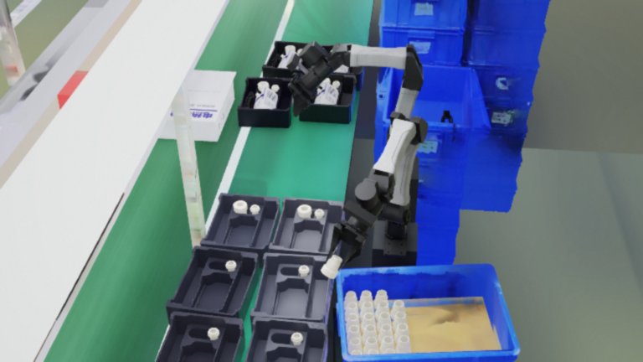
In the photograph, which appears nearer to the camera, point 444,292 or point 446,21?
point 444,292

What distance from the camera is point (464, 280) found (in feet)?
7.542

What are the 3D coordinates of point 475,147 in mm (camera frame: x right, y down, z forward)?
(709, -153, 3479)

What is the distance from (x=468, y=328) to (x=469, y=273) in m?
0.166

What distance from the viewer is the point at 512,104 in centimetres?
331.7

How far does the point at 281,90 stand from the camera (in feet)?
10.088

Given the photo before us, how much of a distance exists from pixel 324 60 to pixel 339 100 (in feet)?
1.817

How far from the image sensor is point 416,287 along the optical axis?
7.576 feet

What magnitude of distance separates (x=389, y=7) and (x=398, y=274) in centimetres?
130.8

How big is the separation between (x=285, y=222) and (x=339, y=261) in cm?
46.7

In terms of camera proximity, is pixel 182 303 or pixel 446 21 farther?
pixel 446 21

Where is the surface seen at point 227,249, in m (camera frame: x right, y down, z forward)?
(-0.282, 0.204, 2.257)

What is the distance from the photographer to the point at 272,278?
7.370 ft

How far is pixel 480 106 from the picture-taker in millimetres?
3344

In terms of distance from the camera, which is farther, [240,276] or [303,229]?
[303,229]

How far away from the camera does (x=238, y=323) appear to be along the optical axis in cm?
200.1

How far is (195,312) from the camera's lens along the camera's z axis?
2047mm
